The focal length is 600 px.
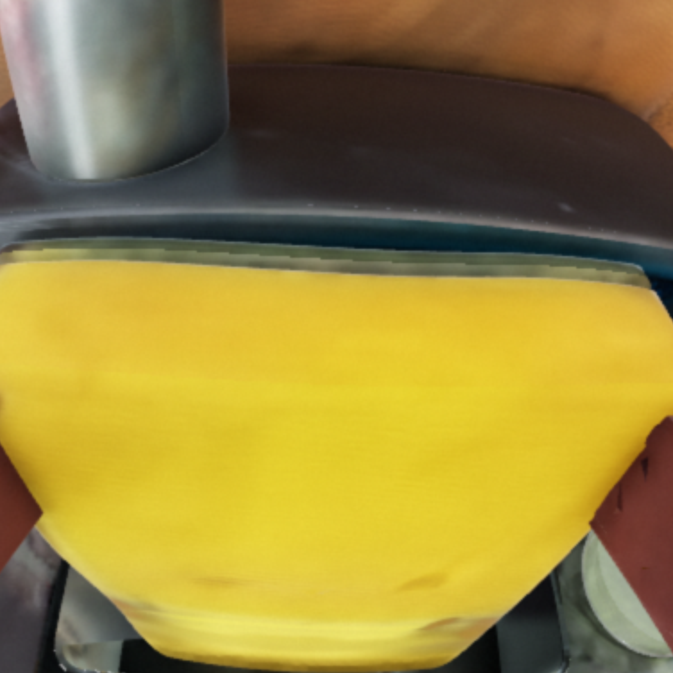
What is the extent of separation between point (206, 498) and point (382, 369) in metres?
0.028

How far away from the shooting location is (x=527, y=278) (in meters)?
0.066

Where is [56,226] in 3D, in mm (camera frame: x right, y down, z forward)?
(-35, -14, 68)

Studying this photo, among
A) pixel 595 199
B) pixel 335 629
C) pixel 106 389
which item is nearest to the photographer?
pixel 106 389

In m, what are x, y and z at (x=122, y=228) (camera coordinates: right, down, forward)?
(-0.026, -0.014, 0.068)

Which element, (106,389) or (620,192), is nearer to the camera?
(106,389)

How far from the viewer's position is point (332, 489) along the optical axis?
2.57 inches

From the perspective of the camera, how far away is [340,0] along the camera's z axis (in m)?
0.099

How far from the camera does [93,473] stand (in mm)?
64

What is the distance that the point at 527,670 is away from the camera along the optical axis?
0.463 ft

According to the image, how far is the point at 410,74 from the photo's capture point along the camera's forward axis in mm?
105

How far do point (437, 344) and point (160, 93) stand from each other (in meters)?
0.044

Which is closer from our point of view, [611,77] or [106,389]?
[106,389]

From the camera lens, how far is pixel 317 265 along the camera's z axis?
0.215 ft

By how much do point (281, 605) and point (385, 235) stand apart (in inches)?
2.59

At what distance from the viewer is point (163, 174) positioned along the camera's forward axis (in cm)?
7.4
